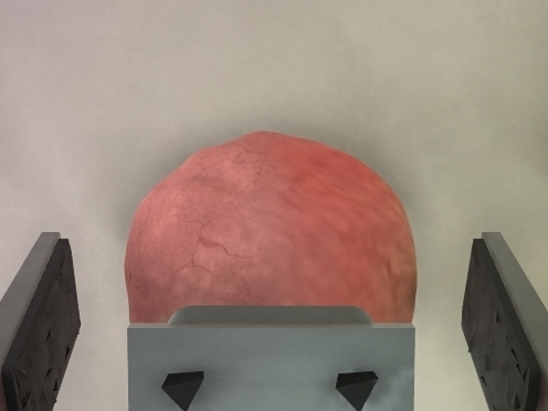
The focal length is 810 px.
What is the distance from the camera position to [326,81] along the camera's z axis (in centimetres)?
20.9

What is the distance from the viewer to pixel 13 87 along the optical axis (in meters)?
0.208

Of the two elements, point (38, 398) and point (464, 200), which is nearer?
point (38, 398)

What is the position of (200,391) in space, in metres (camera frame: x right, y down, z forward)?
(-0.007, 0.018, 0.076)

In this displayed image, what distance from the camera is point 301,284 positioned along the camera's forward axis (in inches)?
5.96

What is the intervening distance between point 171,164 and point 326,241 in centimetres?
7.1

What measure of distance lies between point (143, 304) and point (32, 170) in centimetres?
6.7

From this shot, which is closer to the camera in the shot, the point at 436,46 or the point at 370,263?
the point at 370,263

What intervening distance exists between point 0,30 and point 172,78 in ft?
0.149

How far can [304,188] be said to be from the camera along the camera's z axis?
0.522 feet

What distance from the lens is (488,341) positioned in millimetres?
160

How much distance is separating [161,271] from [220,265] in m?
0.014

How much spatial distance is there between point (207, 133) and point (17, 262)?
6.2 cm

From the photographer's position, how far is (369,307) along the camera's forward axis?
0.530 ft

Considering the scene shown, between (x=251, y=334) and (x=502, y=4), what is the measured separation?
0.157 m

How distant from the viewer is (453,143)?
0.693ft

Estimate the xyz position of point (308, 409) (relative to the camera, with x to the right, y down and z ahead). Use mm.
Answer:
(3, 19, 76)

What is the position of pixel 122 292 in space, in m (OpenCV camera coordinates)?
(-0.041, 0.023, 0.217)

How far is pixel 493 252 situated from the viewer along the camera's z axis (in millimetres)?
167

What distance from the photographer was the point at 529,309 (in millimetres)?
149
